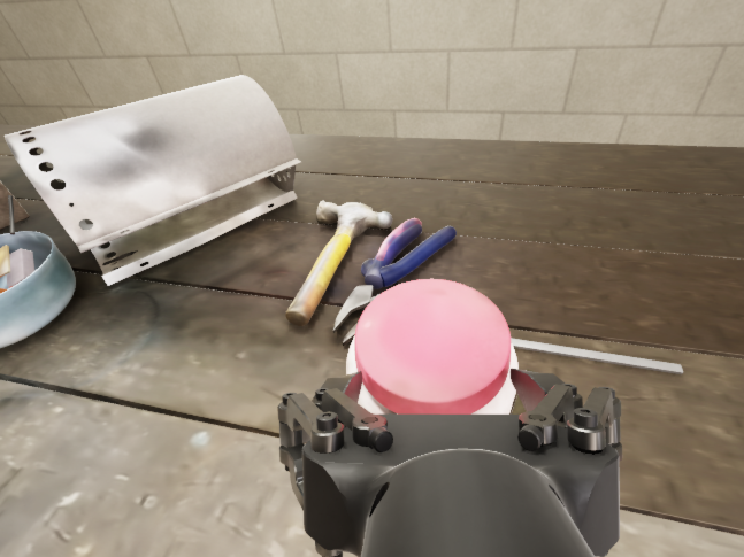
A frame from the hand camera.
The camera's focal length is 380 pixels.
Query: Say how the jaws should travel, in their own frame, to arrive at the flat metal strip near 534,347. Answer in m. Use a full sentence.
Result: In the end effector's own frame, reaching the flat metal strip near 534,347 takes a move of 0.102m to the right, 0.015m down and 0.138m forward.
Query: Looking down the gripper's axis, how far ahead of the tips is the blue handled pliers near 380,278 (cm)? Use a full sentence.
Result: To be level with the blue handled pliers near 380,278, the gripper must still advance 19.5cm.
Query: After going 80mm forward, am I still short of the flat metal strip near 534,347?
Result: Yes.
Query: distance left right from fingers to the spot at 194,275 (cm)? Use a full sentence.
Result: The lateral move that lines the hand up with the spot at 194,275 is 28.9cm to the left.
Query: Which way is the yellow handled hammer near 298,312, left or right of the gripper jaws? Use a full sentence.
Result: Aligning the TCP with the yellow handled hammer near 298,312 requires a shift to the left.
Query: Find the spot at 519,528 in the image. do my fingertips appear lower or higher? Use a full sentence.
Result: In the image, the fingertips appear higher than the spot at 519,528.
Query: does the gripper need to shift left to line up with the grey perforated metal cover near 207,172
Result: Yes.
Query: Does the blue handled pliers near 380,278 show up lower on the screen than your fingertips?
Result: No.
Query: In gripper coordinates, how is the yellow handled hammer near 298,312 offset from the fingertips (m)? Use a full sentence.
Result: Measured from the fingertips in the gripper's own frame, the yellow handled hammer near 298,312 lies 0.131m to the left, 0.013m up and 0.152m forward.
